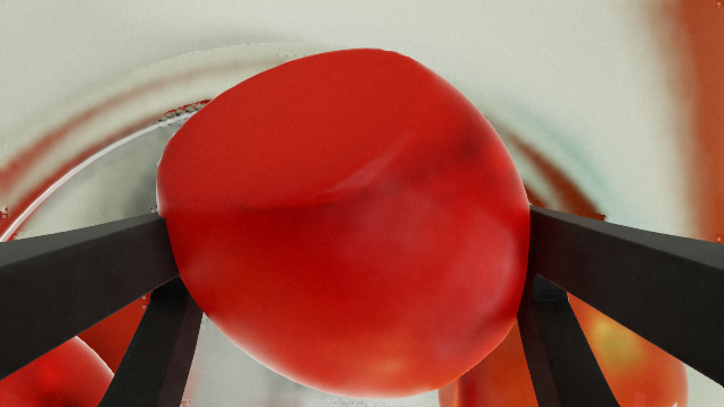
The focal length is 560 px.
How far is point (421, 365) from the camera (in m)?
0.093
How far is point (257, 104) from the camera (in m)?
0.084
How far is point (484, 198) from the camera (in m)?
0.081
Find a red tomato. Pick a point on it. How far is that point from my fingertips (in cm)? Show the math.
Where the fingertips would meet: pixel (359, 237), depth ≈ 10.5 cm
Red tomato: pixel (339, 166), depth ≈ 7.4 cm
Forward = object depth - fingertip depth = 7.4 - 10.5 = -3.1 cm
Right of the fingertips ≈ -0.2 cm
Down from the fingertips ≈ -1.1 cm
Straight-line distance = √(forward² + right² + down²) = √((-3.1)² + (-0.2)² + (-1.1)²) = 3.3 cm
